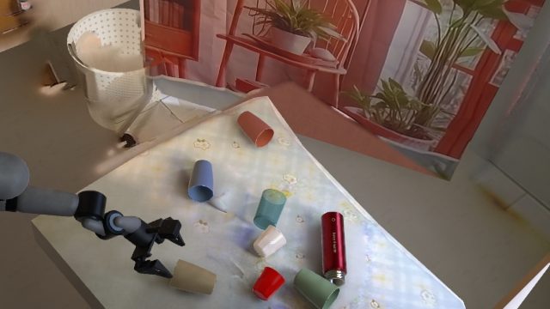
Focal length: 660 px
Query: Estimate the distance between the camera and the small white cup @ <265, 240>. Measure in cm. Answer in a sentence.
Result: Seen from the camera, the small white cup @ <265, 240> lies at a depth of 171 centimeters.
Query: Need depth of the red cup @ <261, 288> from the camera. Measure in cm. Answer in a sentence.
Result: The photo places the red cup @ <261, 288> at a depth of 163 centimeters.
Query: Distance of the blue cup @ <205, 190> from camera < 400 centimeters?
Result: yes
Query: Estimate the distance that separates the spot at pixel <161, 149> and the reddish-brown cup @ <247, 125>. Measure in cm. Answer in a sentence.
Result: Going straight from the spot at pixel <161, 149> to the reddish-brown cup @ <247, 125> covers 26 centimeters.
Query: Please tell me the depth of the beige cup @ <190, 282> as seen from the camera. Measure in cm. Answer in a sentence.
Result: The distance between the camera and the beige cup @ <190, 282> comes out to 161 centimeters.
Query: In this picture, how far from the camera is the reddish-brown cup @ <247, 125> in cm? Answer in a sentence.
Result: Along the camera's viewing axis, the reddish-brown cup @ <247, 125> is 195 centimeters out.
